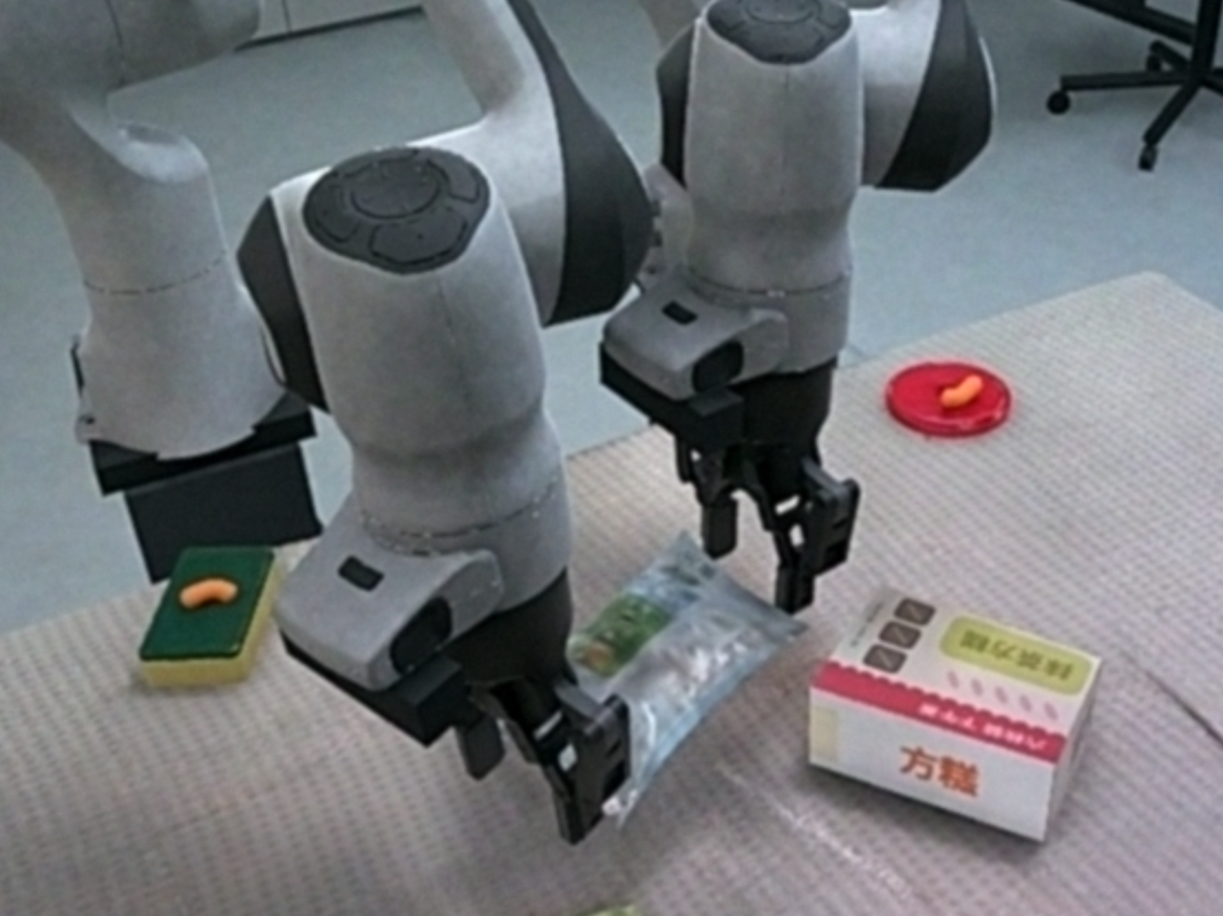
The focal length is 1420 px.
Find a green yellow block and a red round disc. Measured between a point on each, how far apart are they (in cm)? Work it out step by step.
Green yellow block: at (195, 632), depth: about 91.9 cm
Red round disc: at (919, 385), depth: about 114.5 cm
Difference across the image: about 53.9 cm
Depth difference = 114.5 - 91.9 = 22.6 cm
Distance = sqrt(difference across the image^2 + depth difference^2) = sqrt(53.9^2 + 22.6^2) = 58.4 cm
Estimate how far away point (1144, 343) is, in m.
1.197
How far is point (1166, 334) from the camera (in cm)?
120.7
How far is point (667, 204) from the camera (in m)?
1.248
